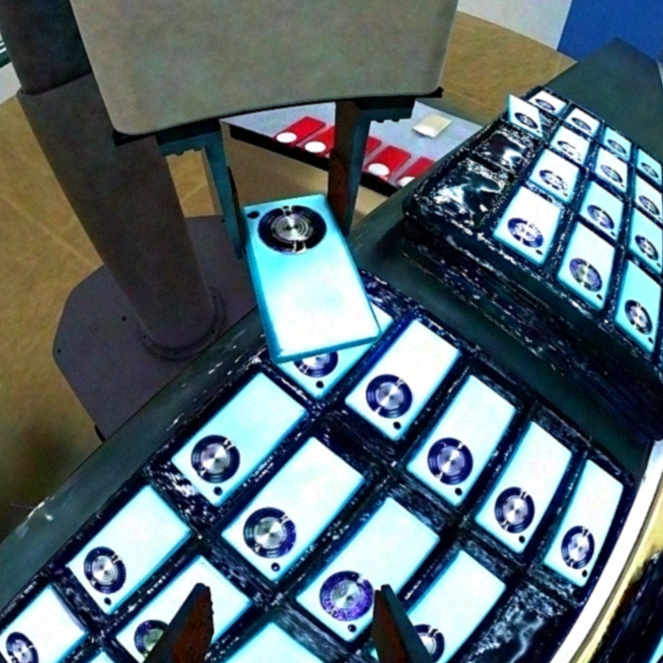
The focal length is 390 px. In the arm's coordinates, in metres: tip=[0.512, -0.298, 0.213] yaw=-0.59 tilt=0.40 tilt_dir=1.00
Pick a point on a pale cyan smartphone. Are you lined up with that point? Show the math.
Pale cyan smartphone: pixel (339, 605)
Spot straight below the gripper: (298, 583)
Error right in the picture ≈ 0.029 m
Error up in the picture ≈ -0.019 m
Picture right, in the arm's axes = (cos(yaw), sin(yaw)) = (cos(-0.59), sin(-0.59)) = (0.831, -0.556)
Picture up, in the arm's axes = (-sin(yaw), cos(yaw)) = (0.556, 0.831)
Move = error right · picture right + error up · picture up = 0.029 · (0.831, -0.556) + (-0.019) · (0.556, 0.831) = (0.014, -0.032) m
Goal = tip + move = (0.512, -0.298) + (0.014, -0.032) = (0.526, -0.330) m
Length of the move = √(0.014² + (-0.032)²) = 0.035 m
Lined up (within 0.02 m)? 0.035 ≥ 0.02, so no
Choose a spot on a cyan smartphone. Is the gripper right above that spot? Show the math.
Cyan smartphone: pixel (316, 274)
Spot straight below the gripper: (298, 583)
Error right in the picture ≈ 0.012 m
Error up in the picture ≈ 0.161 m
Picture right, in the arm's axes = (cos(yaw), sin(yaw)) = (cos(-0.59), sin(-0.59)) = (0.831, -0.556)
Picture up, in the arm's axes = (-sin(yaw), cos(yaw)) = (0.556, 0.831)
Move = error right · picture right + error up · picture up = 0.012 · (0.831, -0.556) + 0.161 · (0.556, 0.831) = (0.099, 0.127) m
Goal = tip + move = (0.512, -0.298) + (0.099, 0.127) = (0.611, -0.171) m
Length of the move = √(0.099² + 0.127²) = 0.161 m
Lined up (within 0.02 m)? 0.161 ≥ 0.02, so no
